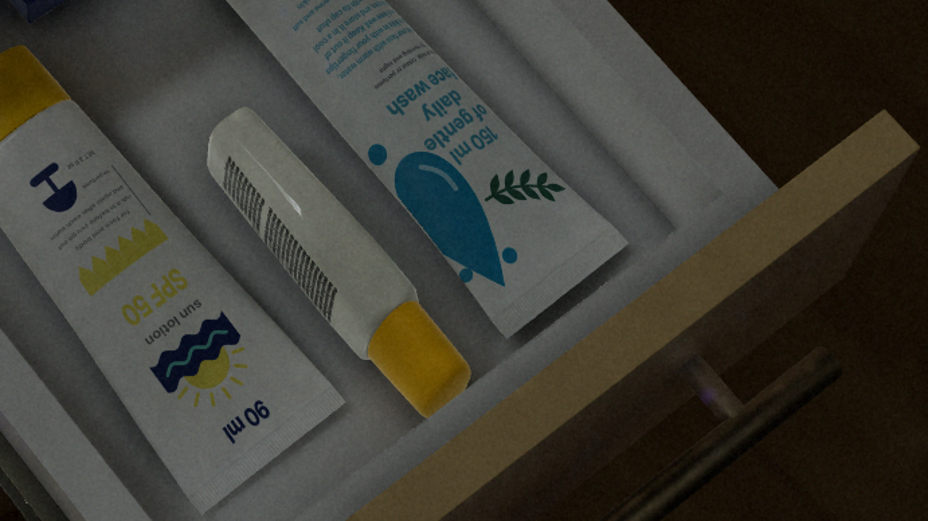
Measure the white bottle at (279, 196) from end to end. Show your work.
Actual size ≈ 8.7 cm
Edges: (217, 124), (384, 319)
Size in pixels = √((384 - 217)² + (319 - 124)²) = 257 px
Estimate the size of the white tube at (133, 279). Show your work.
Actual size ≈ 13.7 cm
Edges: (16, 129), (273, 458)
Size in pixels = √((273 - 16)² + (458 - 129)²) = 417 px
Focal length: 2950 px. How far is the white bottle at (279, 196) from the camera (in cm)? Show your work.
Depth = focal length · actual size / size in pixels = 2950 · 8.7 / 257 = 99.9 cm
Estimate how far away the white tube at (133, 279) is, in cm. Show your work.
Depth = focal length · actual size / size in pixels = 2950 · 13.7 / 417 = 96.9 cm
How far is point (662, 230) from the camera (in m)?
1.007
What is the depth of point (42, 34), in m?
1.019
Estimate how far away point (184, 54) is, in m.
1.021
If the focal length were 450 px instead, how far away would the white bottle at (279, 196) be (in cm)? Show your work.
Depth = focal length · actual size / size in pixels = 450 · 8.7 / 257 = 15.2 cm
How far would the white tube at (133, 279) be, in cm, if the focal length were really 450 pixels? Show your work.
Depth = focal length · actual size / size in pixels = 450 · 13.7 / 417 = 14.8 cm
